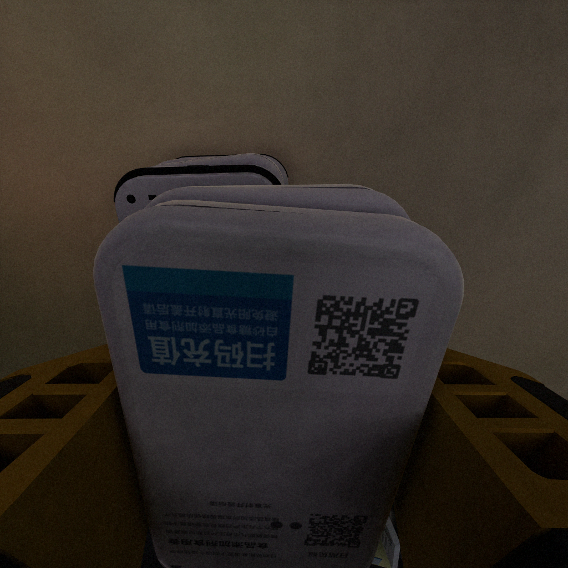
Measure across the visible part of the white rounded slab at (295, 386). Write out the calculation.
True size ≈ 5.6 cm
Edges: (117, 386), (433, 386)
Size in pixels = 433 − 117 = 316 px
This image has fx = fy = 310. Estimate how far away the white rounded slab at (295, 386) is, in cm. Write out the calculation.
Depth = focal length × true size / size in pixels = 310 × 5.6 / 316 = 5.5 cm
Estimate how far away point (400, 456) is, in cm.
6.2
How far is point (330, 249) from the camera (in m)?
0.044
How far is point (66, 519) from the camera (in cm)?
4.7
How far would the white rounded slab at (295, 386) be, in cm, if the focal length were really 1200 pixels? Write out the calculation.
Depth = focal length × true size / size in pixels = 1200 × 5.6 / 316 = 21.3 cm
